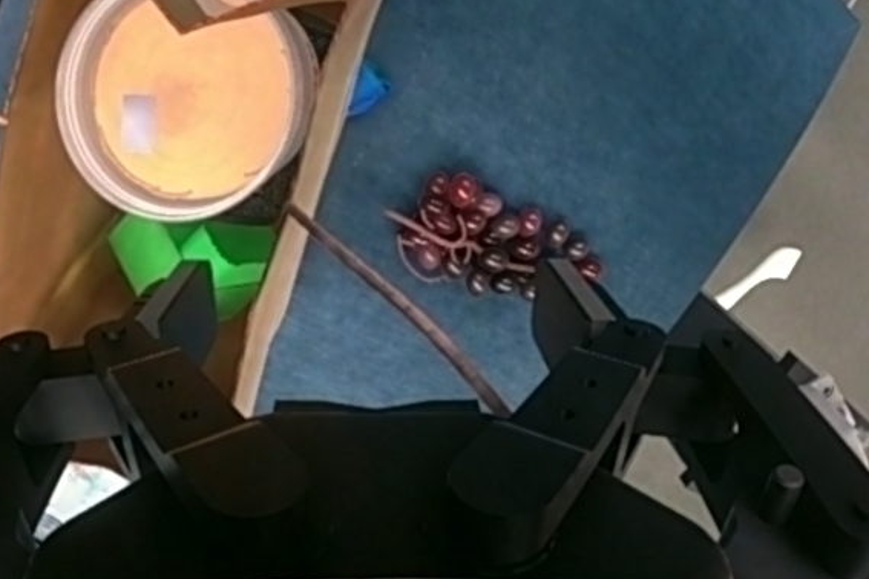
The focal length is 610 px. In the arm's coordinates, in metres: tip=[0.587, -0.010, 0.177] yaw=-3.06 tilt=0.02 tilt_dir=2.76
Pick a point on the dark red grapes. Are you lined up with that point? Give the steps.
Dark red grapes: pixel (501, 273)
Spot straight below the gripper: (365, 122)
Gap right in the picture ≈ 0.096 m
Gap up in the picture ≈ -0.101 m
Picture right, in the arm's axes = (cos(yaw), sin(yaw)) = (cos(-3.06), sin(-3.06)) = (-0.997, -0.082)
Picture up, in the arm's axes = (-sin(yaw), cos(yaw)) = (0.082, -0.997)
Move = gap right * picture right + gap up * picture up = 0.096 * (-0.997, -0.082) + (-0.101) * (0.082, -0.997) = (-0.104, 0.093) m
Target = tip + move = (0.587, -0.010) + (-0.104, 0.093) = (0.483, 0.083) m
Distance to move = sqrt((-0.104)^2 + 0.093^2) = 0.140 m
Lined up (within 0.02 m)? 0.140 >= 0.02, so no
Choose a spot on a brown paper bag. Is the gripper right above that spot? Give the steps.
Brown paper bag: pixel (28, 279)
Spot straight below the gripper: (365, 122)
Gap right in the picture ≈ -0.142 m
Gap up in the picture ≈ -0.029 m
Picture right, in the arm's axes = (cos(yaw), sin(yaw)) = (cos(-3.06), sin(-3.06)) = (-0.997, -0.082)
Picture up, in the arm's axes = (-sin(yaw), cos(yaw)) = (0.082, -0.997)
Move = gap right * picture right + gap up * picture up = -0.142 * (-0.997, -0.082) + (-0.029) * (0.082, -0.997) = (0.139, 0.041) m
Target = tip + move = (0.587, -0.010) + (0.139, 0.041) = (0.726, 0.031) m
Distance to move = sqrt(0.139^2 + 0.041^2) = 0.145 m
Lined up (within 0.02 m)? 0.145 >= 0.02, so no
